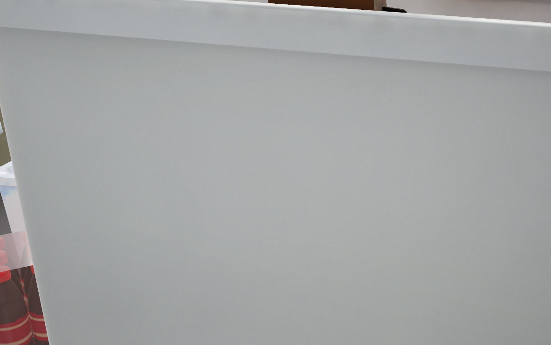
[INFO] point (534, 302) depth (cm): 28
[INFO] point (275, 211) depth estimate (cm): 29
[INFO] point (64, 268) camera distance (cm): 32
